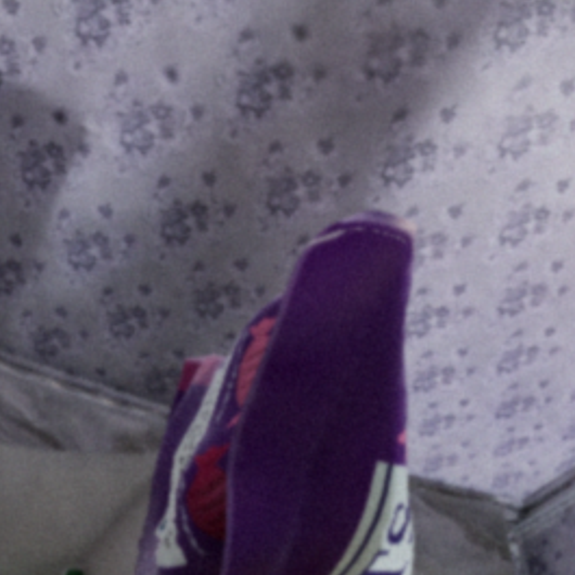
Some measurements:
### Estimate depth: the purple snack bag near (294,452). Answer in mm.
76 mm.

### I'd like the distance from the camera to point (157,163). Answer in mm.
It's about 457 mm away.

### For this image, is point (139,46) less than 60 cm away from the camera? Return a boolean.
True

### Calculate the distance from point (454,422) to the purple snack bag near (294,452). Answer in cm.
Somewhere around 65.5 cm.

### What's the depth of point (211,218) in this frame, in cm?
The depth is 49.3 cm.

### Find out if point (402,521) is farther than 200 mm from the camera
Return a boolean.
False

